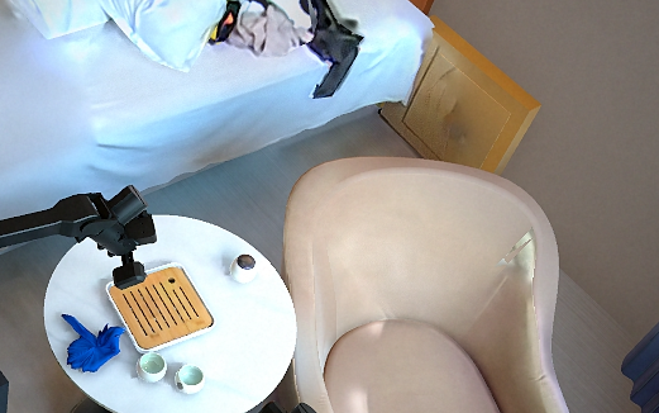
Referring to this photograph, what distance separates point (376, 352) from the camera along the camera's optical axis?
2627mm

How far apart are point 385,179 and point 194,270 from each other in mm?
602

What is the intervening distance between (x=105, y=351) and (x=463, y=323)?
1.168 m

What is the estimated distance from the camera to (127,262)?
185.2 cm

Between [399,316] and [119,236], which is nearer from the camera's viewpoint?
[119,236]

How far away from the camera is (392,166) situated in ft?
8.259

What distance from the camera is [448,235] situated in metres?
2.649

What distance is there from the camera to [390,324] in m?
2.721

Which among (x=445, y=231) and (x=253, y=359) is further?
(x=445, y=231)

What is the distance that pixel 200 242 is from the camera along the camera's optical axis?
2316 millimetres

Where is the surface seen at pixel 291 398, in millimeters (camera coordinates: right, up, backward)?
(-98, -496, -2327)

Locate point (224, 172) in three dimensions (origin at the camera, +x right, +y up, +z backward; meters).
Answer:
(-0.414, 0.132, -3.557)

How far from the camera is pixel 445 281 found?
2.717 m

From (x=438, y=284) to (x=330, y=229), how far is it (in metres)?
0.455

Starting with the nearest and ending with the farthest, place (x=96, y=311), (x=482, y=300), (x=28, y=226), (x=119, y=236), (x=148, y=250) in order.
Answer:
1. (x=28, y=226)
2. (x=119, y=236)
3. (x=96, y=311)
4. (x=148, y=250)
5. (x=482, y=300)

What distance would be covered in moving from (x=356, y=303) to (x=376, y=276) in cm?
9.9

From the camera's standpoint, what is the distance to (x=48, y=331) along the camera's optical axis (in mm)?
2021
